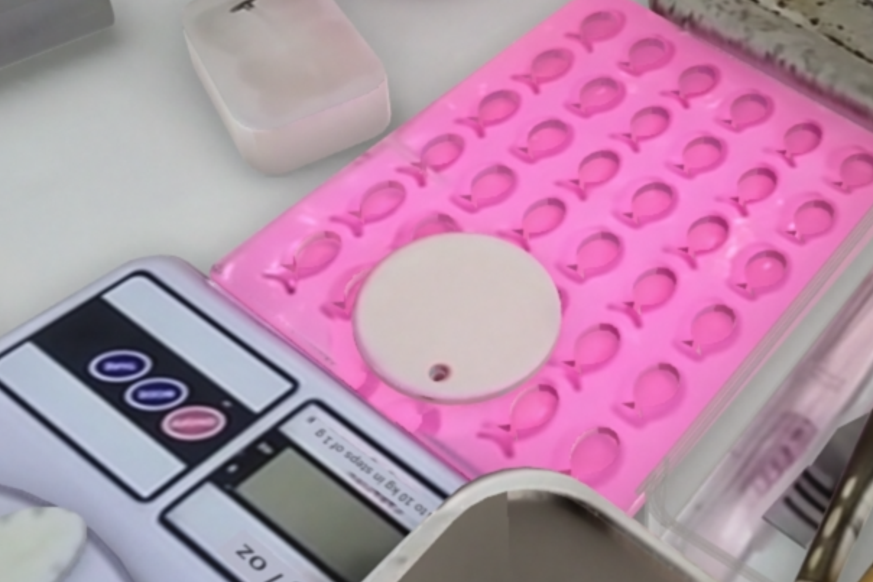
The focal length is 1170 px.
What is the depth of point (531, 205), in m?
0.39
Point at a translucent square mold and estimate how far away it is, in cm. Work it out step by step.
Position in the image: (323, 106)
Edges: (211, 98), (362, 36)
Apparent size = √((362 - 211)² + (98 - 36)²) = 163 px
Real size ≈ 5.8 cm
Depth = focal length × real size / apparent size = 1170 × 5.8 / 163 = 41.6 cm
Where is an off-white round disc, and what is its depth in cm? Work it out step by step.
Position in the image: (457, 325)
Edges: (351, 318), (560, 318)
Apparent size = 560 - 351 = 209 px
Real size ≈ 6.4 cm
Depth = focal length × real size / apparent size = 1170 × 6.4 / 209 = 35.8 cm
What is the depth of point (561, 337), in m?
0.36
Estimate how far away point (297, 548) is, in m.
0.30
